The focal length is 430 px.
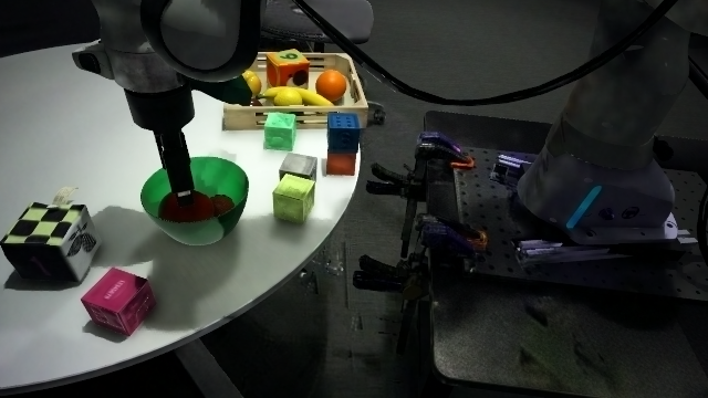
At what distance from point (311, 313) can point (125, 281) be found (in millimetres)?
950

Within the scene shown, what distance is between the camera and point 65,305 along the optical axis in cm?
56.3

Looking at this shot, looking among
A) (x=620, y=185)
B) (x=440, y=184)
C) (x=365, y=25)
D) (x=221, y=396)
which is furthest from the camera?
(x=365, y=25)

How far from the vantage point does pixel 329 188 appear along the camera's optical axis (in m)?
0.78

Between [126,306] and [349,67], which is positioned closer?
[126,306]

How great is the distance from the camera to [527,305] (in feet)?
1.84

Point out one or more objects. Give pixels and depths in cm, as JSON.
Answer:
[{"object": "light yellow green cube", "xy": [292, 192], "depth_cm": 68.8}, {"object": "pink cube", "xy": [120, 302], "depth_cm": 51.5}, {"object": "blue cube", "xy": [339, 133], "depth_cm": 74.8}, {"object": "checkered cube", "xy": [61, 239], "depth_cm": 54.4}, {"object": "orange fruit", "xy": [329, 83], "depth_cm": 96.8}, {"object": "multicoloured toy cube", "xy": [289, 65], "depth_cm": 97.1}]

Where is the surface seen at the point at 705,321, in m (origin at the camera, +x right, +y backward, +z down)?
(0.462, -0.562, 0.161)

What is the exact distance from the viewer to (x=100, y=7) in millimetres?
420

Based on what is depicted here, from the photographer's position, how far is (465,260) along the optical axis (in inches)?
23.51

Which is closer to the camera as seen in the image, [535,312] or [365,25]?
[535,312]

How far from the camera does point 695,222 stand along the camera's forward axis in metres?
0.69

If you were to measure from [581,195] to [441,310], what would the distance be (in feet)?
0.79

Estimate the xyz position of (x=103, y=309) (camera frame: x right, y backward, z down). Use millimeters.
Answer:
(-301, -513, 132)

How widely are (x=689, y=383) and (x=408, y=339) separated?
94.9 centimetres

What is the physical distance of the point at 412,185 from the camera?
31.24 inches

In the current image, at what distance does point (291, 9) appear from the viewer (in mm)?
1867

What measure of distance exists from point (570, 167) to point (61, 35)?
1.93 m
